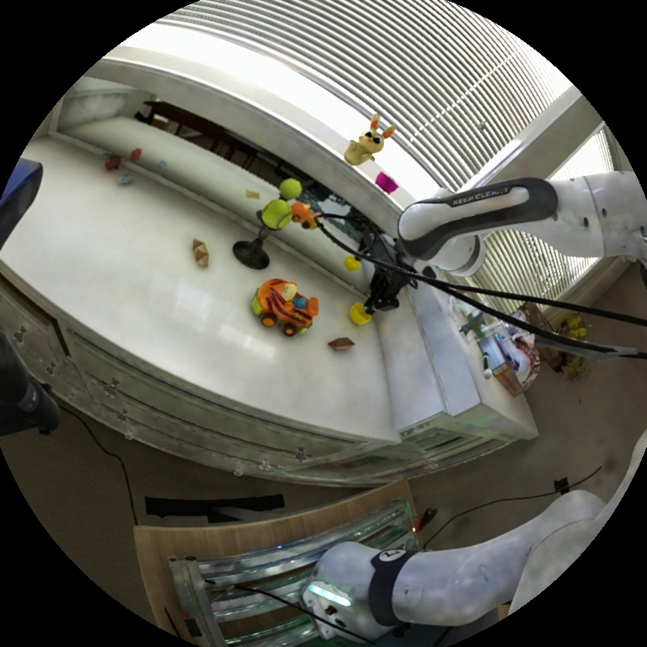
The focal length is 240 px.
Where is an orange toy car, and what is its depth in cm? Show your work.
Location: (282, 305)
Endpoints: (255, 292), (312, 320)
Size in pixels = sqrt((312 - 255)**2 + (320 - 292)**2) = 64 px
True size ~ 11.8 cm
Depth = focal length * true size / size in pixels = 240 * 11.8 / 64 = 44.2 cm
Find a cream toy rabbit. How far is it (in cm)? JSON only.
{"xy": [374, 143], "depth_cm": 38.4}
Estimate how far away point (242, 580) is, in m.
0.166
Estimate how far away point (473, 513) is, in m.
0.862
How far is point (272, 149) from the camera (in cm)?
43.4
